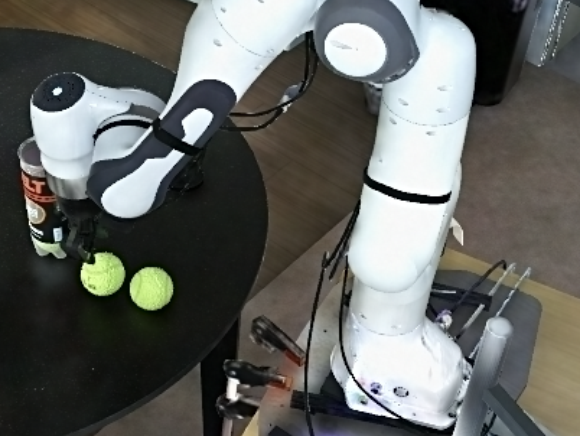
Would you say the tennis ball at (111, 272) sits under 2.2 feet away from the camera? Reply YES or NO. NO.
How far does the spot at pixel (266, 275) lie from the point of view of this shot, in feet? 9.3 feet or so.
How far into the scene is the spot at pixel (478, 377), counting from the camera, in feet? Estimated at 3.9 feet.
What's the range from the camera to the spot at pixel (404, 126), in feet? The spot at pixel (404, 126) sits about 4.2 feet away.
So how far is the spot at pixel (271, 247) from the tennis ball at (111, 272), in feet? Approximately 4.1 feet.
